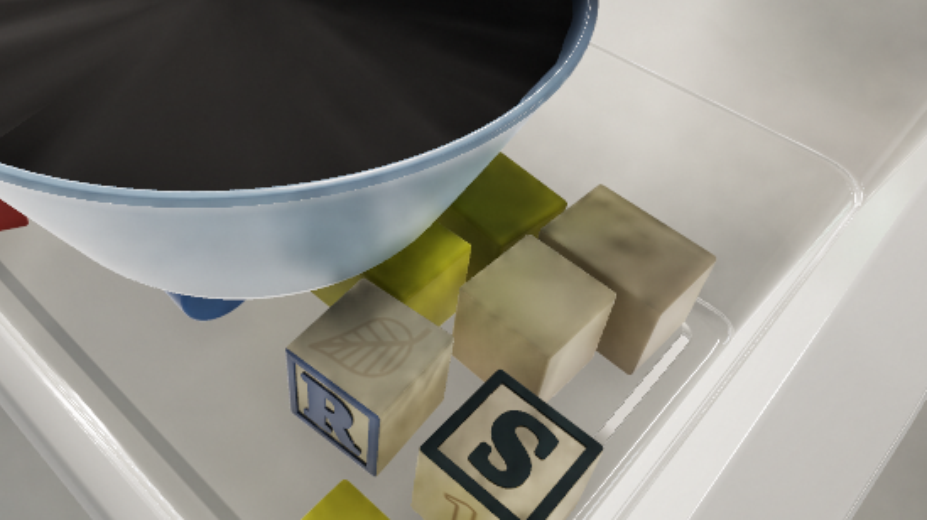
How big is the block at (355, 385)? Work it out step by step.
True size ≈ 4.2 cm
Edges: (317, 433), (415, 311)
Apparent size = √((415 - 317)² + (433 - 311)²) = 156 px
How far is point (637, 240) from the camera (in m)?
0.22
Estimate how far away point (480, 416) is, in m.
0.18
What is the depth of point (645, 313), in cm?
20.8
